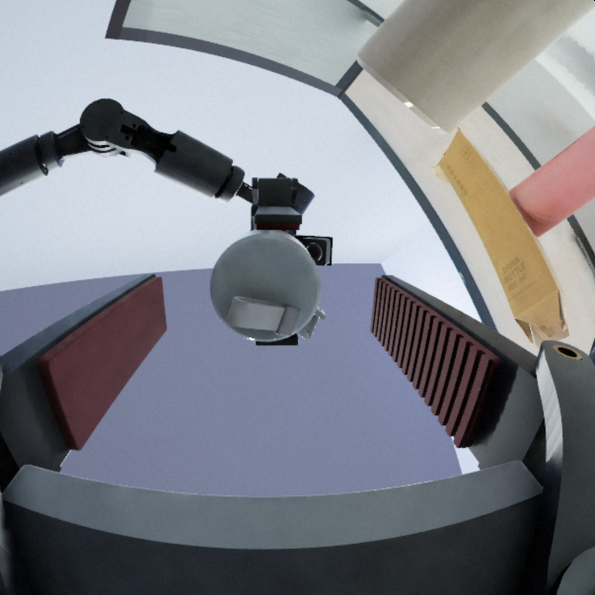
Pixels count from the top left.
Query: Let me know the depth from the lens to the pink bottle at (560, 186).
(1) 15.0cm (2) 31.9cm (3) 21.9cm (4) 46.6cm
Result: 3
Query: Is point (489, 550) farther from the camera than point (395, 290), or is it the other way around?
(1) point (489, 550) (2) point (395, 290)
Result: 2
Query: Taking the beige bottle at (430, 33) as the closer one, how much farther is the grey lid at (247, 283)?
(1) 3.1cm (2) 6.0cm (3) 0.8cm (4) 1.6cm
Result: 2
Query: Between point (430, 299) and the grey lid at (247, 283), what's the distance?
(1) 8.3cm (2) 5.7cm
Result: 1
